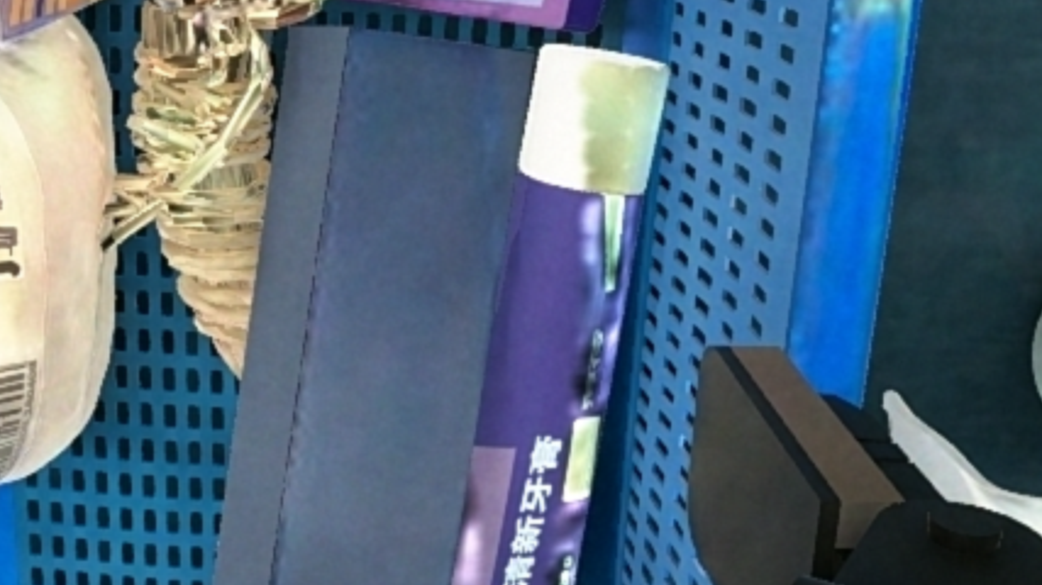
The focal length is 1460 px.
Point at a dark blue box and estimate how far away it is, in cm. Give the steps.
Pixel: (379, 301)
Opposite edges: (249, 330), (485, 364)
Size in the image = sqrt((485 - 249)^2 + (364 - 330)^2) = 238 px
True size ≈ 6.2 cm
Distance = focal length * true size / size in the image = 1460 * 6.2 / 238 = 38.0 cm
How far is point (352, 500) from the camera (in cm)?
36.1
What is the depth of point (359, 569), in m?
0.365
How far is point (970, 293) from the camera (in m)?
0.401
